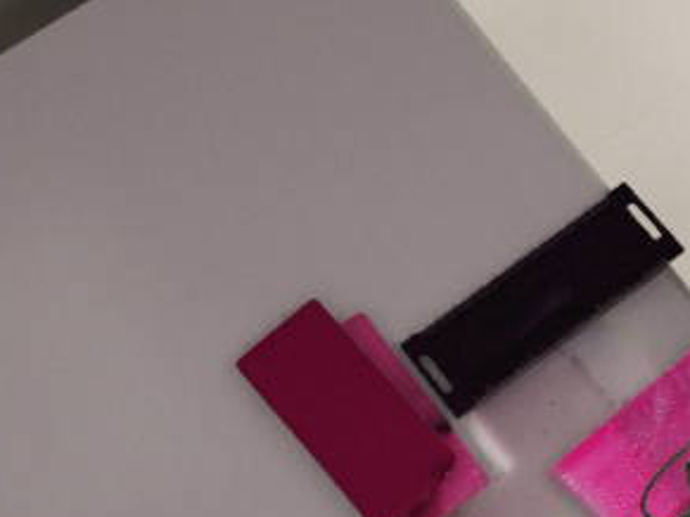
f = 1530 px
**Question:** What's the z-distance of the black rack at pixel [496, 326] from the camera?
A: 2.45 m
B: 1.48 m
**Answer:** A: 2.45 m

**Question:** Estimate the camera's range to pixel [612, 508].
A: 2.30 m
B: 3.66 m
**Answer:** A: 2.30 m

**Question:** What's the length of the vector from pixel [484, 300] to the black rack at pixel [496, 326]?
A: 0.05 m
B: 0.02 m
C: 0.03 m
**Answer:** A: 0.05 m

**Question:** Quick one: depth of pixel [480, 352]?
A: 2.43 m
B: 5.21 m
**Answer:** A: 2.43 m

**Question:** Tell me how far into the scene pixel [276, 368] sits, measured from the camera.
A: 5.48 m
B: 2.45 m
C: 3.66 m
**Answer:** B: 2.45 m

